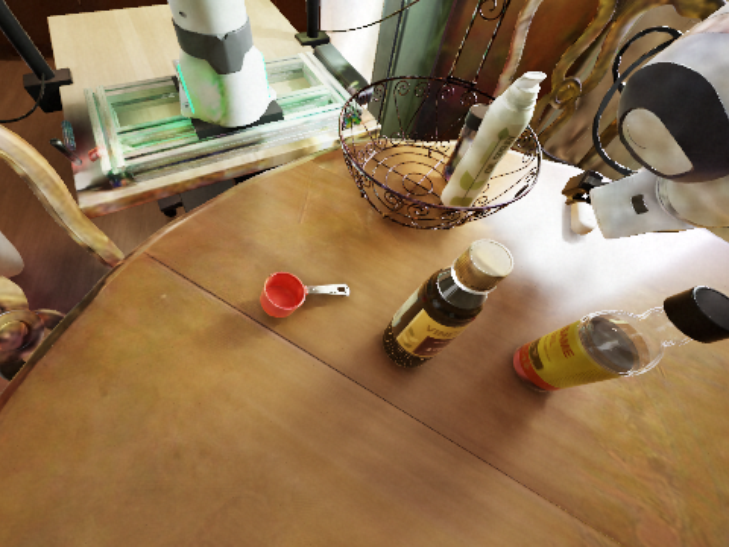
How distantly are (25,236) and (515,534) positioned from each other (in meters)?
1.906

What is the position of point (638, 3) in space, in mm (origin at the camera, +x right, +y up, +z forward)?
(684, 689, 839)

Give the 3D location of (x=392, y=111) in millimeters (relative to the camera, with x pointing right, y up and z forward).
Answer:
(94, 647, 1197)

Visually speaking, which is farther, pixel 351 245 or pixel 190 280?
pixel 351 245

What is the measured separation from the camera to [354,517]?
0.982ft

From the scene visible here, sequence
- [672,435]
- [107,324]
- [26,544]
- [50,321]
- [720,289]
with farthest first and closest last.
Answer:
1. [720,289]
2. [50,321]
3. [672,435]
4. [107,324]
5. [26,544]

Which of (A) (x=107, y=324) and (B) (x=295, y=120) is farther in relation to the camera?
(B) (x=295, y=120)

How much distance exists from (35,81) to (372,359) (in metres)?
0.913

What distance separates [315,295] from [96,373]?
0.913 ft

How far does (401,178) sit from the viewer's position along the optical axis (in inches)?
22.11

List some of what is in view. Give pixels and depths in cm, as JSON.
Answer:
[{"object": "dark wire basket", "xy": [529, 131], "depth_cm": 48.9}, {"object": "white spray bottle", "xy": [477, 166], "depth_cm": 44.6}, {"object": "red measuring cup", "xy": [289, 295], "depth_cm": 40.1}, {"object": "clear bottle", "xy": [588, 354], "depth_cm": 30.8}, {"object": "dark bottle", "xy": [441, 307], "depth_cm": 25.7}]

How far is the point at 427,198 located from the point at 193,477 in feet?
1.701

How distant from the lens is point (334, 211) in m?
0.496

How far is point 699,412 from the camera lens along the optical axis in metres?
0.425

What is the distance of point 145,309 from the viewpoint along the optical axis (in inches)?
14.19

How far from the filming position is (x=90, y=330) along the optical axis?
335mm

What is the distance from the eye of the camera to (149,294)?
371 millimetres

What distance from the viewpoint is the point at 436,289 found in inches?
10.12
